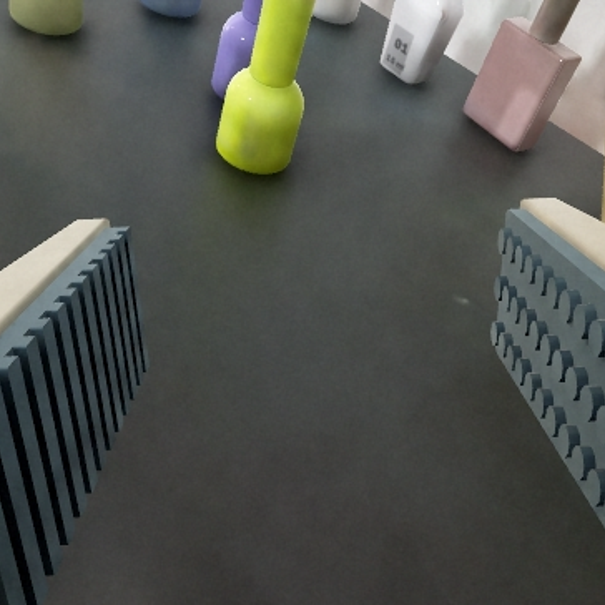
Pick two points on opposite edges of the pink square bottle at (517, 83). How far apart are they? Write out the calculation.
Real size ≈ 3.9 cm
Edges: (482, 64), (556, 105)
Size in the image = √((556 − 482)² + (105 − 64)²) = 85 px
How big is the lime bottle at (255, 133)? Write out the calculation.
Real size ≈ 3.1 cm
Edges: (246, 170), (269, 86)
Size in the image = √((269 − 246)² + (170 − 86)²) = 87 px
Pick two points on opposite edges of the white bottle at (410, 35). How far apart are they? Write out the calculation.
Real size ≈ 3.0 cm
Edges: (387, 30), (447, 45)
Size in the image = √((447 − 387)² + (45 − 30)²) = 62 px
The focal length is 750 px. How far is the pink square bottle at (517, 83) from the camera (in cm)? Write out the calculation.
Depth = focal length × real size ÷ size in the image = 750 × 3.9 ÷ 85 = 34.4 cm
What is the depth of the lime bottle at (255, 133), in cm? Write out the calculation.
Depth = focal length × real size ÷ size in the image = 750 × 3.1 ÷ 87 = 26.7 cm
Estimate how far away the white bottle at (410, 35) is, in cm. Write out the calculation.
Depth = focal length × real size ÷ size in the image = 750 × 3.0 ÷ 62 = 36.3 cm
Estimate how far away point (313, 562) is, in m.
0.186
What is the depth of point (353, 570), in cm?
18.7
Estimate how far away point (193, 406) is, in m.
0.209
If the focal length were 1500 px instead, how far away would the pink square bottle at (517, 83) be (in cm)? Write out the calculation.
Depth = focal length × real size ÷ size in the image = 1500 × 3.9 ÷ 85 = 68.8 cm
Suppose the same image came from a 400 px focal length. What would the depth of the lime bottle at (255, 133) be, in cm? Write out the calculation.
Depth = focal length × real size ÷ size in the image = 400 × 3.1 ÷ 87 = 14.3 cm
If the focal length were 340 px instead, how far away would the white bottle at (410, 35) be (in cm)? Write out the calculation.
Depth = focal length × real size ÷ size in the image = 340 × 3.0 ÷ 62 = 16.5 cm
